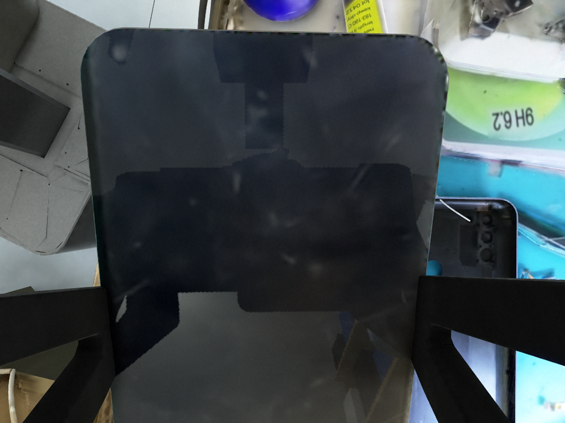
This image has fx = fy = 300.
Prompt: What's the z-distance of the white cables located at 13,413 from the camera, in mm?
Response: 237 mm.

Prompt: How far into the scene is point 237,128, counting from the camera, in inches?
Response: 2.4 in.

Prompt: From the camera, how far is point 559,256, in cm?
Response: 17.0 cm.

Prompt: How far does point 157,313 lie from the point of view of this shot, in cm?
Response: 6.9 cm.

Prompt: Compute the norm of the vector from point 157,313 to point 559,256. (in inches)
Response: 8.2 in.

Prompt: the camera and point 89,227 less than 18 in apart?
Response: Nope.

